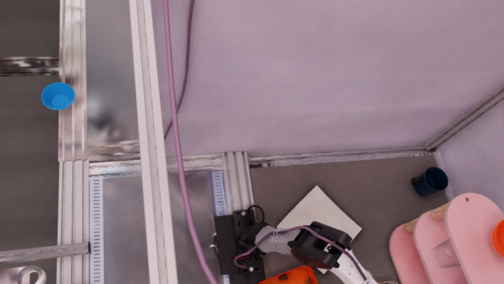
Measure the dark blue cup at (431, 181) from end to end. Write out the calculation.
Real size: about 11.8 cm
Opposite edges: (416, 191), (445, 173)
Size in pixels = sqrt((445 - 416)^2 + (191 - 173)^2) = 34 px
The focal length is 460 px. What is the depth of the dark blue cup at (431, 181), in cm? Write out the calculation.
Distance = focal length * real size / size in pixels = 460 * 11.8 / 34 = 159.6 cm
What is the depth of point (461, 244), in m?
1.205
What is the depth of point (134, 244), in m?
1.412
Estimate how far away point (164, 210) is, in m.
0.524
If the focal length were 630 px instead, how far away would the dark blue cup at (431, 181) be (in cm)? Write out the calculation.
Distance = focal length * real size / size in pixels = 630 * 11.8 / 34 = 218.6 cm
